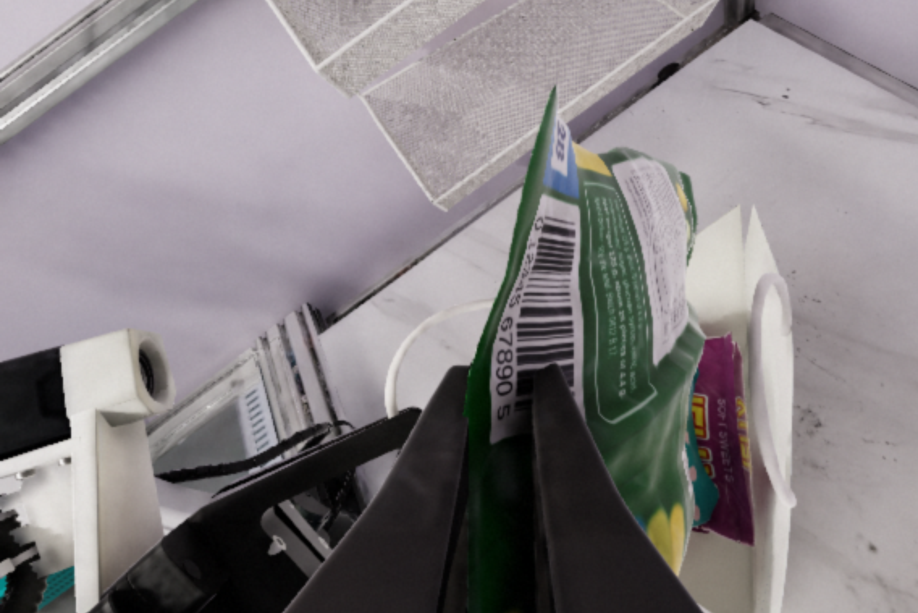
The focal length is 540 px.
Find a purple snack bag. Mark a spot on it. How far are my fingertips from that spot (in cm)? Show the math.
Where the fingertips would meet: at (504, 388), depth ≈ 9.7 cm
Purple snack bag: at (721, 463), depth ≈ 34.1 cm
Ahead = object depth - fingertip depth = 34.1 - 9.7 = 24.4 cm
Right of the fingertips ≈ 13.2 cm
Down from the fingertips ≈ 11.3 cm
Total distance = sqrt(ahead^2 + right^2 + down^2) = sqrt(24.4^2 + 13.2^2 + 11.3^2) = 30.0 cm
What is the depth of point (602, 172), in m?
0.11
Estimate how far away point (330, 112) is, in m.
0.56
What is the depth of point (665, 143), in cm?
64.8
